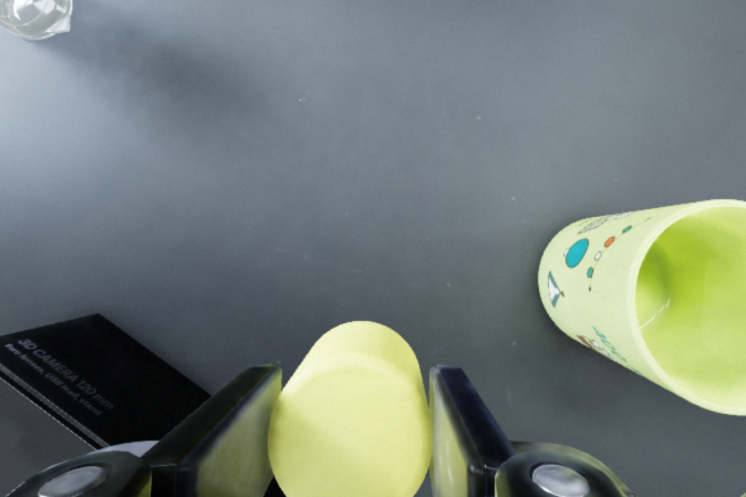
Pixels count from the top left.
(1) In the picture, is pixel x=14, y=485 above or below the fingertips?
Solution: Below.
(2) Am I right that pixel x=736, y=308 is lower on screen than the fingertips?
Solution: Nope.
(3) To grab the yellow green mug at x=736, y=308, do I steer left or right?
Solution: Right.
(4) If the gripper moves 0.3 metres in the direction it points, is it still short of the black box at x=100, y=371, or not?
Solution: Nope.
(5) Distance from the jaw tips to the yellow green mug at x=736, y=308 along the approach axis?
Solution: ~0.111 metres.
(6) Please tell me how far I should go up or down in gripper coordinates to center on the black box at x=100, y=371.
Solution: 0.033 metres down.
